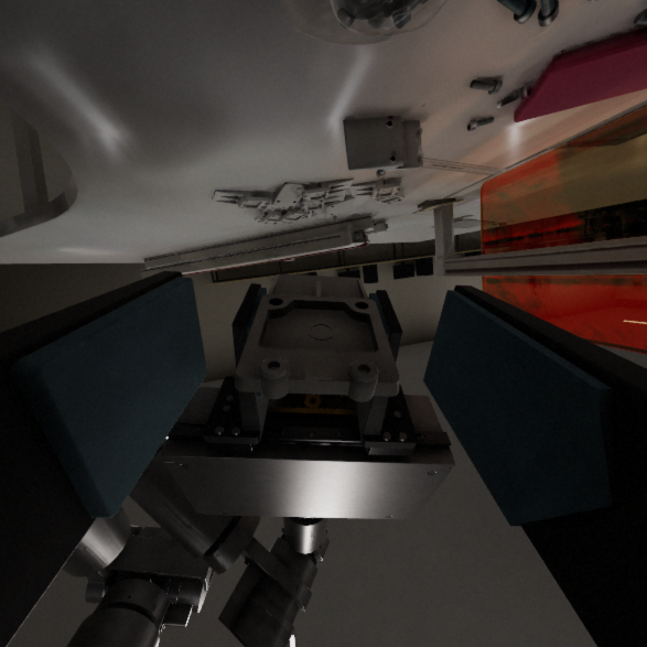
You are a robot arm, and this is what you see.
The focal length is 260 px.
**Judging by depth only, is point x=268, y=27 nearer to the viewer than the grooved rail at x=259, y=240?**
Yes

**Estimate depth: point x=122, y=60.**
Depth: 6.2 inches.

**What's the z-distance of the off-white rail at x=279, y=252 from the camera?**
Looks like 31.3 inches.

**How far away does the pink box at x=586, y=64 sit from the point where this was shot?**
Somewhere near 7.8 inches.

**How much distance separates the camera from the bracket at x=403, y=142?**
About 10.6 inches from the camera.

